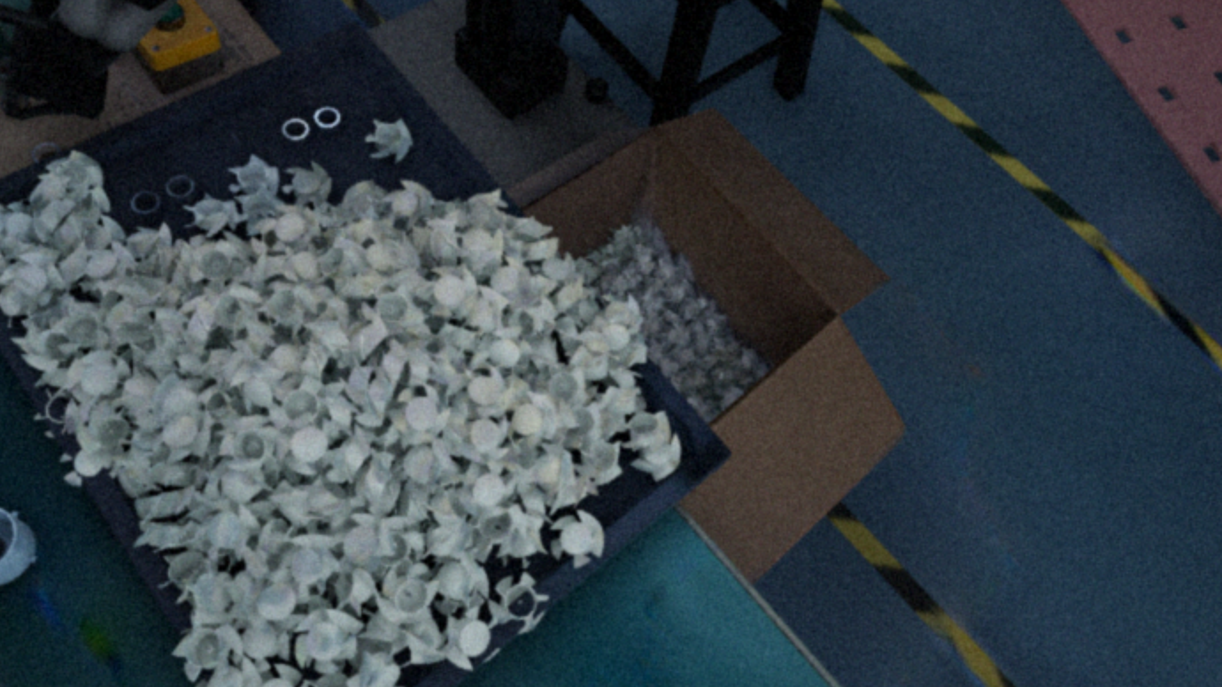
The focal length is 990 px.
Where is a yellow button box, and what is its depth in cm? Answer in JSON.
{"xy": [195, 61], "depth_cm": 96.0}
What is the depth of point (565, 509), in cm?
82.3
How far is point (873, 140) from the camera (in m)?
2.042
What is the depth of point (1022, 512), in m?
1.698
